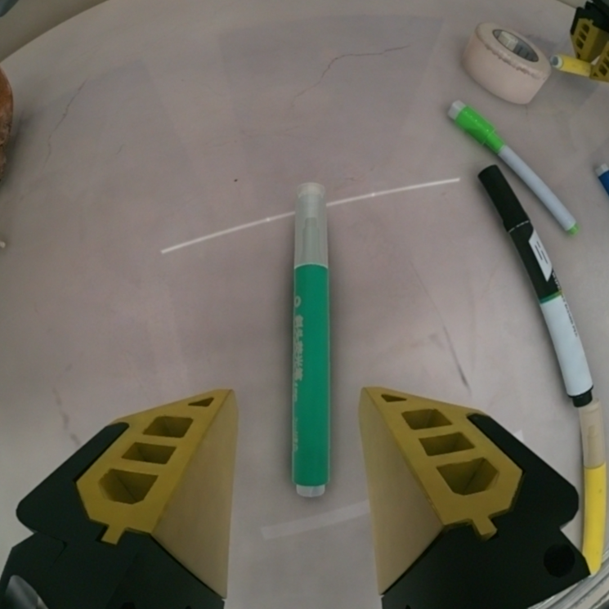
What's nearer the camera in this picture, the yellow pen at x=598, y=501 or the tape roll at x=527, y=77? Reply in plain English.
The yellow pen at x=598, y=501 and the tape roll at x=527, y=77 differ in depth, and the closer of them is the yellow pen.

Based on this photo, what's the distance between the yellow pen at x=598, y=501 and the light green pen cap at x=469, y=125? Report lengths in cm. Reply in plain English.
Between the yellow pen at x=598, y=501 and the light green pen cap at x=469, y=125, the distance is 25.3 centimetres.

Is the light green pen cap at x=469, y=125 nearer to the camera than the spot at pixel x=73, y=391, or the other way round? Reply in plain English.
Looking at the spot at pixel x=73, y=391 and the light green pen cap at x=469, y=125, what sits nearer the lens is the spot at pixel x=73, y=391.

How far into the scene is the spot at pixel x=414, y=253, counting from the camera? Report lengths in cm. Reply in plain English.
The spot at pixel x=414, y=253 sits 15.3 centimetres from the camera.

Tell me if the spot at pixel x=358, y=591 is nearer to the camera than 6.1 centimetres. Yes or no?
No

